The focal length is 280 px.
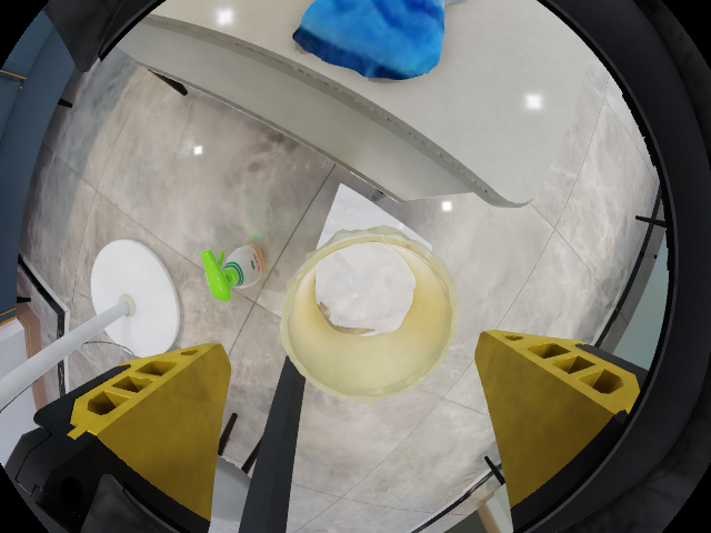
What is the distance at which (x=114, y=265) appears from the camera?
56.8 cm

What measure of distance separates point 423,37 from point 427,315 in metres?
0.414

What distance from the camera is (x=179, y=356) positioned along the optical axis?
74 mm

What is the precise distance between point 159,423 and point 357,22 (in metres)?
0.179

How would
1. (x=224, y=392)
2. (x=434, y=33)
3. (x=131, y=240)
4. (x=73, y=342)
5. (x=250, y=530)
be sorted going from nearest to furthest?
(x=224, y=392) → (x=434, y=33) → (x=250, y=530) → (x=73, y=342) → (x=131, y=240)

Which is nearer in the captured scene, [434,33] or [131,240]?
[434,33]

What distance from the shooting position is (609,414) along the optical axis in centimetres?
3.2

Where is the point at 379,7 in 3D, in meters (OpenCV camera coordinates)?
(0.012, -0.135, 0.101)

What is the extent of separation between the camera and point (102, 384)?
48 millimetres

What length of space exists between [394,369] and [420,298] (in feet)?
0.444

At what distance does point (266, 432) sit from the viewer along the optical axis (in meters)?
0.399

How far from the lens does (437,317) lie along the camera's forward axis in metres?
0.423

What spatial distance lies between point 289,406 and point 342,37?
1.719 ft

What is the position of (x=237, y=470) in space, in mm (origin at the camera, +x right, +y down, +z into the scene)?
(-251, 433, 447)

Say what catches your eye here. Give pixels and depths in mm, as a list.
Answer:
- green-topped spray bottle (249, 255): 537 mm
- white pedestal fan (148, 305): 596 mm
- cream waste bin (309, 340): 442 mm

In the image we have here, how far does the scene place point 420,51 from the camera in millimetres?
115

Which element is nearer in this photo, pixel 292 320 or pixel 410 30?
pixel 410 30

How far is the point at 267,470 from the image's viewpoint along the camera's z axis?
31.1 centimetres
